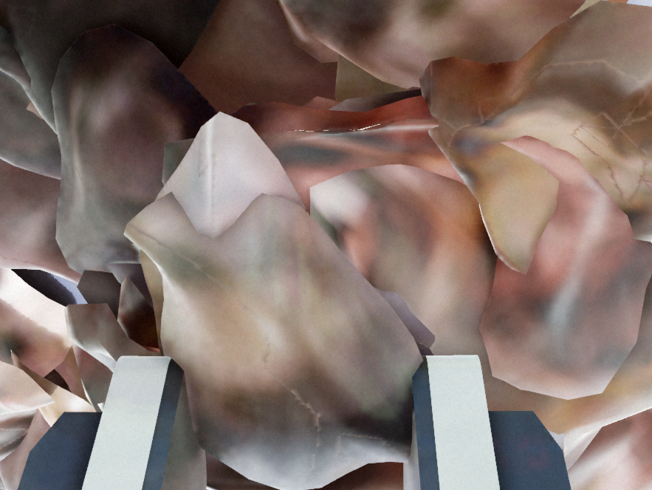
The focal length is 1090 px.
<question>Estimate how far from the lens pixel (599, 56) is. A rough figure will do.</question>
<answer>About 11 centimeters.</answer>
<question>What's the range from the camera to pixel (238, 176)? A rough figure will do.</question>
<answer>About 9 centimeters.</answer>
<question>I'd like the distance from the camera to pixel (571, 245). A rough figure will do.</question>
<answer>About 13 centimeters.</answer>
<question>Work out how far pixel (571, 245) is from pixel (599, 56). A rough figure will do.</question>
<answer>About 3 centimeters.</answer>
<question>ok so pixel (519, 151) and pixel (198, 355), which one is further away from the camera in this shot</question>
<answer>Pixel (519, 151).</answer>
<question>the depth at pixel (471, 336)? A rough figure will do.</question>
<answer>About 14 centimeters.</answer>
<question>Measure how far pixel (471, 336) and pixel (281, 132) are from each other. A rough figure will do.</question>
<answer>About 4 centimeters.</answer>
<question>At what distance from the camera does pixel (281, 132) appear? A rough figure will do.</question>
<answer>About 13 centimeters.</answer>
